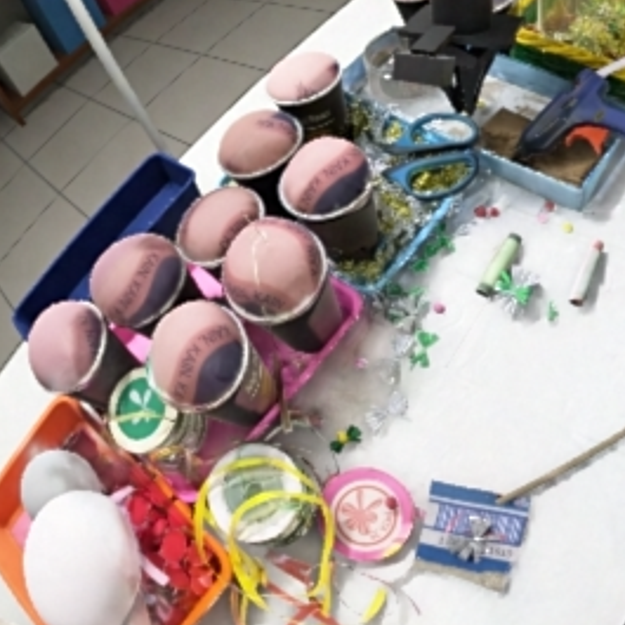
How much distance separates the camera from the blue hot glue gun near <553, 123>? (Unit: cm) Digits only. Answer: 40.7
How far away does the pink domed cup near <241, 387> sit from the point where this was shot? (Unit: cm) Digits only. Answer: 35.0
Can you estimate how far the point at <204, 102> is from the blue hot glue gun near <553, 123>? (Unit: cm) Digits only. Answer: 112.0
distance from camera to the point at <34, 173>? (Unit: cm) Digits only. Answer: 143.9
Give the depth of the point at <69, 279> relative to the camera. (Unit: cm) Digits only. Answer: 54.6
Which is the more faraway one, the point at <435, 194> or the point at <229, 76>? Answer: point at <229, 76>
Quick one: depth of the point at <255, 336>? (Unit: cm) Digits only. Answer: 45.5
